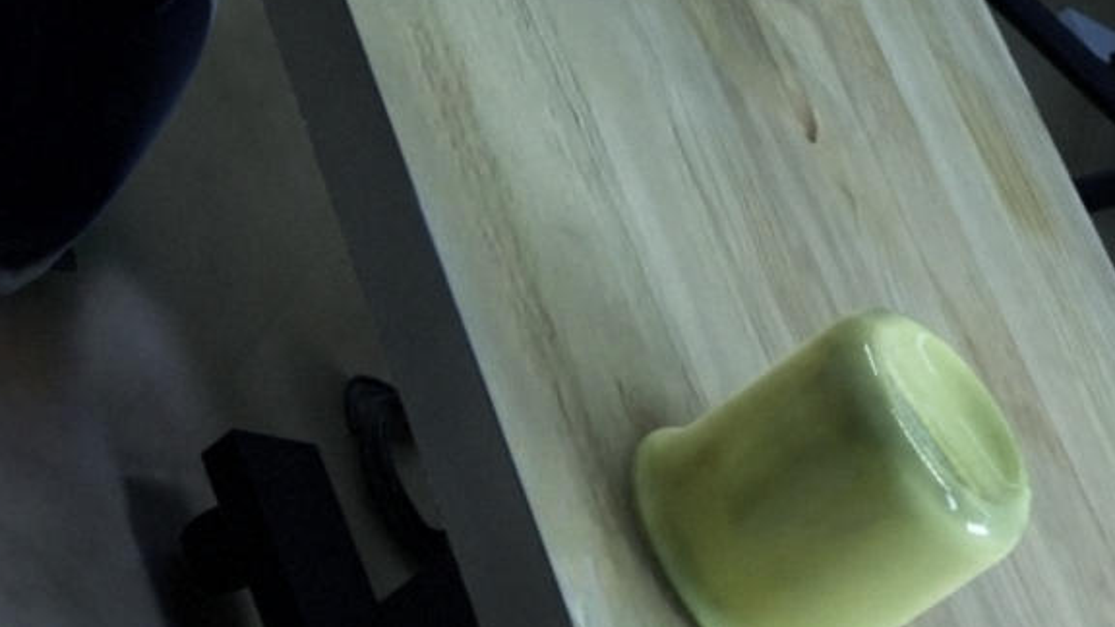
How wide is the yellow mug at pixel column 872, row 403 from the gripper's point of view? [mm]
118 mm.
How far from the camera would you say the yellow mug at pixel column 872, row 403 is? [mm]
972 mm.
